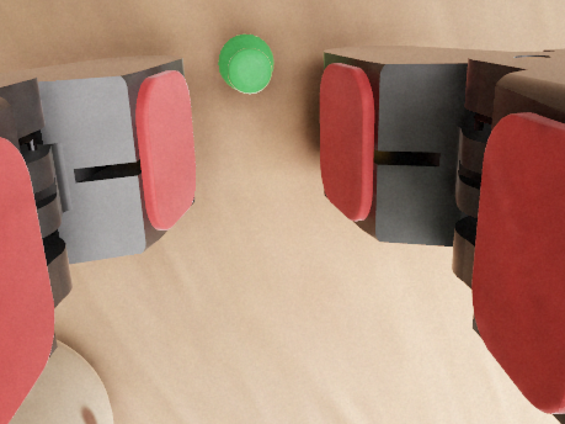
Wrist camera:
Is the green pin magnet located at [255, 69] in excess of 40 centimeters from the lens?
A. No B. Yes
A
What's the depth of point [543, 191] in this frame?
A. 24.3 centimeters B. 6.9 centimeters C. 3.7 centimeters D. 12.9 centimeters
B
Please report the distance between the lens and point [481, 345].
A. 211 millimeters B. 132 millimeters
A
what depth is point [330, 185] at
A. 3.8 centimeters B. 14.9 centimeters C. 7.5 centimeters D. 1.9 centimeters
B
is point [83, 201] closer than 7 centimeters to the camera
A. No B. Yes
A
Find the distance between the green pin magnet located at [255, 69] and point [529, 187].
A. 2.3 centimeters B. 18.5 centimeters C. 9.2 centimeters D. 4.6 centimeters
C
